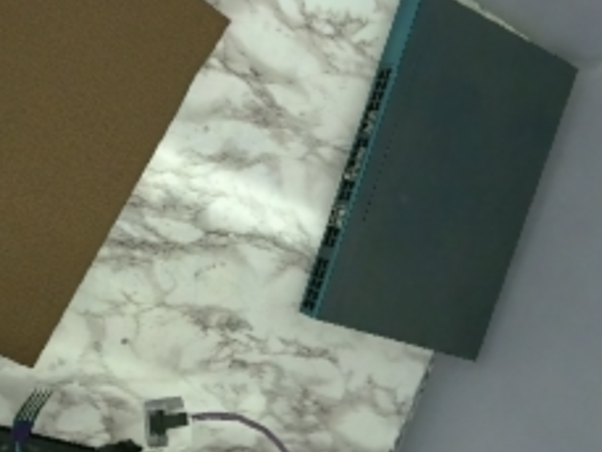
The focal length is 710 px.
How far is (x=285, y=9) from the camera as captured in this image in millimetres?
896

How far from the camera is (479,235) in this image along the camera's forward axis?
3.348 feet

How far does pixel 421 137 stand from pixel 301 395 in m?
0.38

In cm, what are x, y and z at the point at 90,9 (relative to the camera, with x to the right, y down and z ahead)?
(-23.3, -23.4, 79.1)

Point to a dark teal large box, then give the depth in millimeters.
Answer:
[463,77], 973 millimeters

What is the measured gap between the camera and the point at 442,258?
3.271ft

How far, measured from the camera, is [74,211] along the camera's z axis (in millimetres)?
806

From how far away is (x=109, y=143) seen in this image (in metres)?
0.81

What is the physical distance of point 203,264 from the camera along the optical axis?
2.909 ft

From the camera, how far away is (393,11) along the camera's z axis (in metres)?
0.96

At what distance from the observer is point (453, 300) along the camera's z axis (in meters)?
1.01

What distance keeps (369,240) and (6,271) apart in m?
0.45

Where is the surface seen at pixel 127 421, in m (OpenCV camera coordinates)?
(-0.222, 0.250, 0.865)
